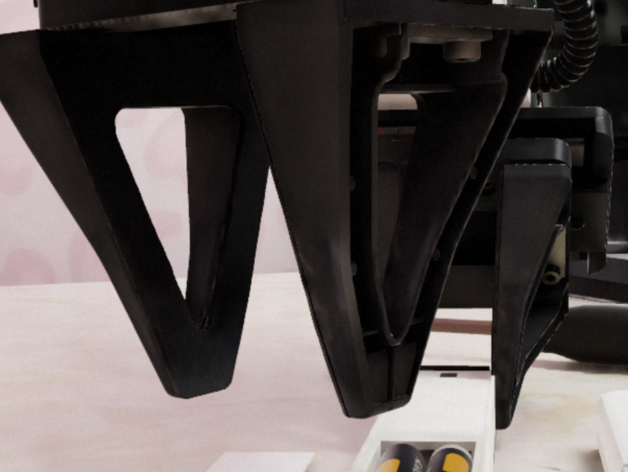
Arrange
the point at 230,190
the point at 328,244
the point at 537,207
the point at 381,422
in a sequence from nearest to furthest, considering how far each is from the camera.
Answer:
the point at 328,244 → the point at 230,190 → the point at 381,422 → the point at 537,207

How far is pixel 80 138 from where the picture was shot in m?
0.25

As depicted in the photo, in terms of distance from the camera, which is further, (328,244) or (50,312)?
(50,312)

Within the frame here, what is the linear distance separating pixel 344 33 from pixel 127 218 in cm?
7.4

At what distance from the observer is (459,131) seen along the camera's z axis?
0.25m

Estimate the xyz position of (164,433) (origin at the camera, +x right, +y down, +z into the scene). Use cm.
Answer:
(-4.7, 6.3, 42.5)

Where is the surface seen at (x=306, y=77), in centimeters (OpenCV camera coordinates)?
(-0.1, -2.5, 21.3)

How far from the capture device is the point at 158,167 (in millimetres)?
1083

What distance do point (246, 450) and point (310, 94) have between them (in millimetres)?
203

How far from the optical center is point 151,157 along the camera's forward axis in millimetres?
1081

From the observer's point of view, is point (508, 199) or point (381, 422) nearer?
point (381, 422)

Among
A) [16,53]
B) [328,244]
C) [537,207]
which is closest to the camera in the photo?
[328,244]

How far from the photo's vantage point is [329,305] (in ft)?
0.77

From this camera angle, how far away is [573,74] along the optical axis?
0.44m

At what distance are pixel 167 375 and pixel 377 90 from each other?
84 mm

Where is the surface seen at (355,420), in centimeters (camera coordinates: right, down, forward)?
(1.4, 6.1, 44.0)

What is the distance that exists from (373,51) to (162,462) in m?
0.20

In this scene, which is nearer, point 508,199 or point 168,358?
point 168,358

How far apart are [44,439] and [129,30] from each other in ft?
0.65

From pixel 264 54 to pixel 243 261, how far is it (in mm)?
78

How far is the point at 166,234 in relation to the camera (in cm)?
108.6

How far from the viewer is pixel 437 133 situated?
0.26 meters

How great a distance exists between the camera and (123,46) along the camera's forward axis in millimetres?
263
